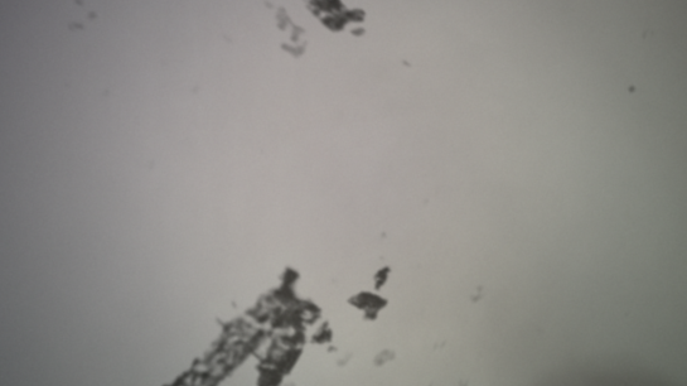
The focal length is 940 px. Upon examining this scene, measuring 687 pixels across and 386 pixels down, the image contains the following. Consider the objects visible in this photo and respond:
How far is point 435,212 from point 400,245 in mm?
14

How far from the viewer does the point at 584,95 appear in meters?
0.281

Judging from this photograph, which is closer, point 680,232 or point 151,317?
point 151,317

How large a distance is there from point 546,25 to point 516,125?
3.2 centimetres

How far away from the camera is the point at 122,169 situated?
8.61 inches

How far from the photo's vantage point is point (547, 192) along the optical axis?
0.274 metres

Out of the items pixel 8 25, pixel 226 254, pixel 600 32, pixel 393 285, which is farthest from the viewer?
pixel 600 32

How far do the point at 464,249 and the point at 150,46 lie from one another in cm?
10.1

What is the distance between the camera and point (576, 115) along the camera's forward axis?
27.9 cm

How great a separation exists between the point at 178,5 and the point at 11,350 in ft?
0.288

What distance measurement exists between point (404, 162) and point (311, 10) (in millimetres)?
47

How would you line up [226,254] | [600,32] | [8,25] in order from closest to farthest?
[8,25] → [226,254] → [600,32]

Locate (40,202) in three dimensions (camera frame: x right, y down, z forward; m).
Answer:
(-0.067, 0.002, 0.210)

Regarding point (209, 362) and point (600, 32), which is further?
point (600, 32)

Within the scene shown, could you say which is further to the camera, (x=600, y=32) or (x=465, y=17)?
(x=600, y=32)

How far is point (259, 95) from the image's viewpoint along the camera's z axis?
9.22 inches

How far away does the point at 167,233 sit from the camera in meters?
0.223

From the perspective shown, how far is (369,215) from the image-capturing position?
0.811ft

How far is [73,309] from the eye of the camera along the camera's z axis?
0.213 meters

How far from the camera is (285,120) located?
0.237 meters

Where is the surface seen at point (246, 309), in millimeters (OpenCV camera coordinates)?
(-24, 29, 231)

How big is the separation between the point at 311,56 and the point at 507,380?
0.107m

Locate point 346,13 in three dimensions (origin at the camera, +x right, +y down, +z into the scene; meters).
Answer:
(0.001, -0.047, 0.246)
